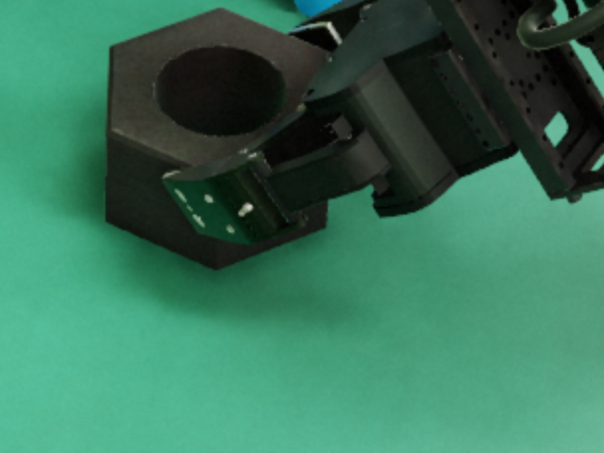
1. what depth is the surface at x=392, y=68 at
4.1 ft
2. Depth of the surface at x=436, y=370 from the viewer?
4.3 ft
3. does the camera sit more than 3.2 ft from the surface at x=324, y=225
yes
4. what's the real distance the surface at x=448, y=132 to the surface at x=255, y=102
0.5 ft
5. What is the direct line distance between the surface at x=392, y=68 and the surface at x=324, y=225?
0.4 ft
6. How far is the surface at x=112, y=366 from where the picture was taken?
4.2 ft
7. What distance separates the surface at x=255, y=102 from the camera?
4.5 ft
